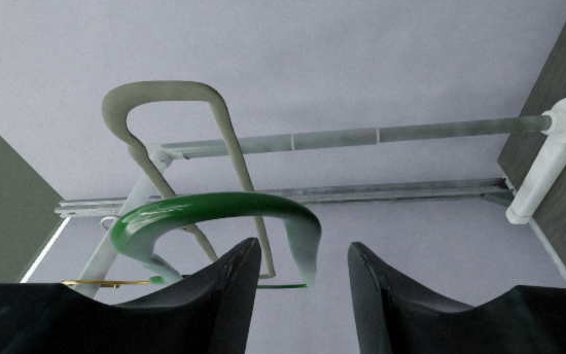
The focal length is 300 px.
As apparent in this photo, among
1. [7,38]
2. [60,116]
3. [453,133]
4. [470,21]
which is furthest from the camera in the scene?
[60,116]

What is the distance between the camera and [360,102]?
0.485 meters

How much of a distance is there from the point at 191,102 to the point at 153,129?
99 mm

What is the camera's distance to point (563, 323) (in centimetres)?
2.8

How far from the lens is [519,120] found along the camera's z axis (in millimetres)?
356

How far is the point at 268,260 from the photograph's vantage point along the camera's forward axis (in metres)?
0.392

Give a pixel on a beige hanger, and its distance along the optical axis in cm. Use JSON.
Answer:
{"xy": [119, 108], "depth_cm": 17.9}

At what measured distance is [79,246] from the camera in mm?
653

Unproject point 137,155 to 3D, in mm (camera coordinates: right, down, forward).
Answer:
(-100, -14, 212)

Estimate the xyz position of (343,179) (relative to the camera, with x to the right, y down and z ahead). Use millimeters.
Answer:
(125, 6, 609)

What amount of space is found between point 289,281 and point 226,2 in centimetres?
43.8

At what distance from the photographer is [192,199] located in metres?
0.063

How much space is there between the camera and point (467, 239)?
53.2 centimetres

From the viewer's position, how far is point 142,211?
0.067m

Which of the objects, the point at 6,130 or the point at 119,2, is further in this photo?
the point at 6,130

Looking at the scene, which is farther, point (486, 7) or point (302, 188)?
point (302, 188)

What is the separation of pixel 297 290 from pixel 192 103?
363 mm

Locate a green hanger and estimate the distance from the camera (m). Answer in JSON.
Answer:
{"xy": [144, 235], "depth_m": 0.075}

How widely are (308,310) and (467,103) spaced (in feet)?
1.396
